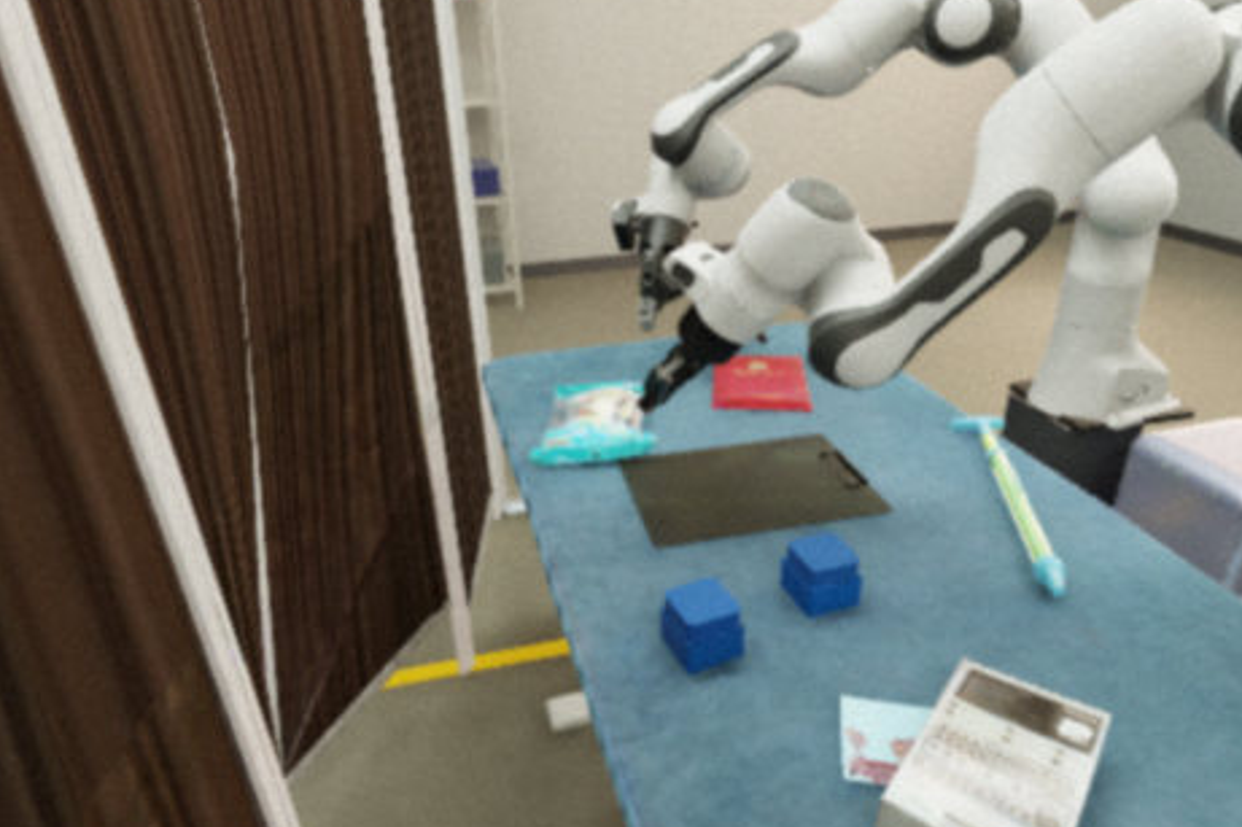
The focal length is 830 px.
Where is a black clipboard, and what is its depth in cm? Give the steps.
Pixel: (836, 486)
Edges: (636, 504), (862, 474)
Size in the image = √((862 - 636)² + (504 - 474)²) = 228 px
Real size ≈ 31.0 cm
Distance = focal length × real size / size in the image = 830 × 31.0 / 228 = 112.9 cm
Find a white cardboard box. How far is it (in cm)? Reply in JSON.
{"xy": [1011, 766], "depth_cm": 64.1}
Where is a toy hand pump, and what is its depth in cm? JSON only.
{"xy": [1017, 505], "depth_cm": 101.1}
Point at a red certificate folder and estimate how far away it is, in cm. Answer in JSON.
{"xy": [763, 391], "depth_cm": 136.0}
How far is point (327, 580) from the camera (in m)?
1.377
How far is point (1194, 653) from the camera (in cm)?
81.5
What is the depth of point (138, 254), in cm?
60.6
